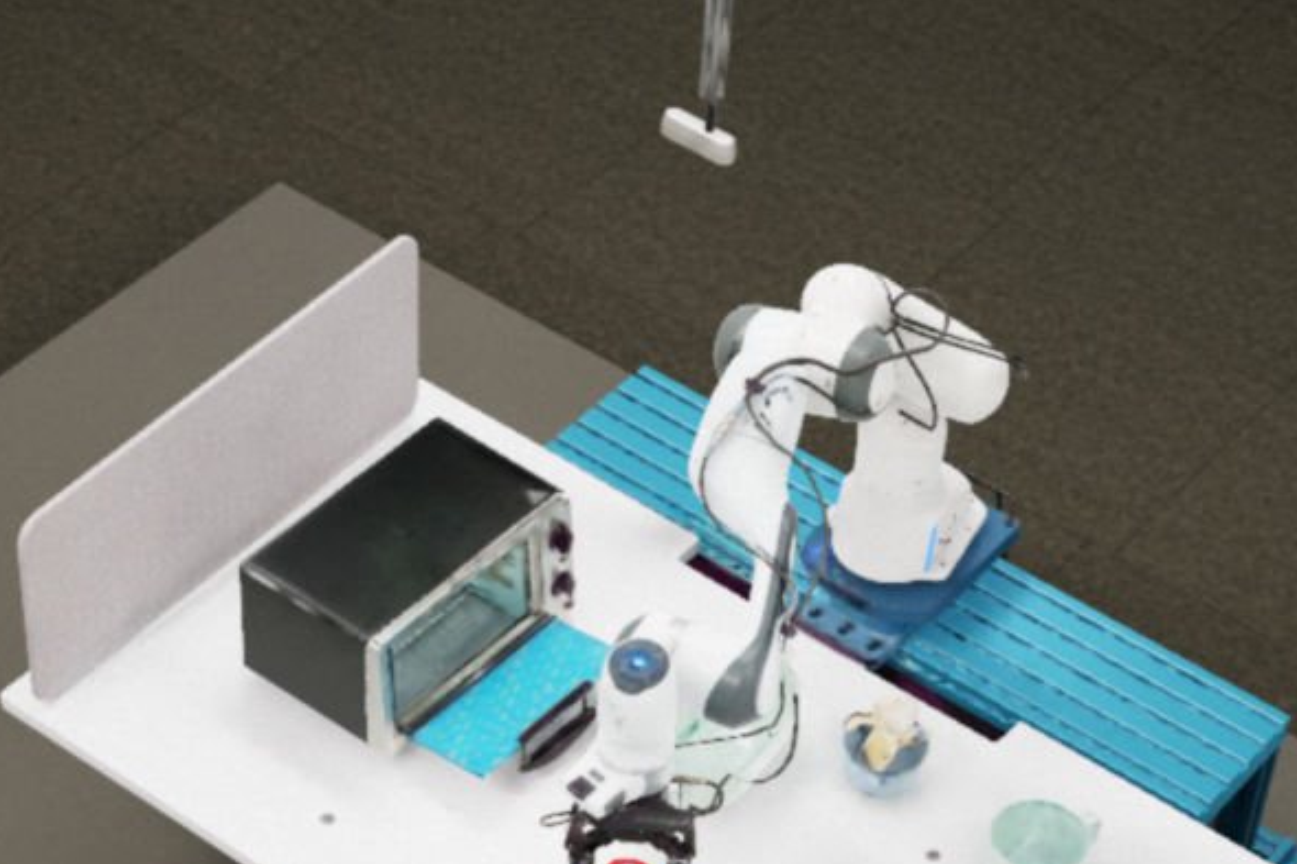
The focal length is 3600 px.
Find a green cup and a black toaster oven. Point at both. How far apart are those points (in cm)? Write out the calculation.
Green cup: pixel (1045, 834), depth ≈ 447.5 cm
Black toaster oven: pixel (388, 632), depth ≈ 441.6 cm
Gap in the image plane ≈ 85.0 cm
Depth gap = 447.5 - 441.6 = 5.9 cm
Distance = √(gap in the image plane² + depth gap²) = √(85.0² + 5.9²) = 85.2 cm
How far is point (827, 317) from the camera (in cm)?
417.4
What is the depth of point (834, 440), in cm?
587.8
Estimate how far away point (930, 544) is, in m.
4.630
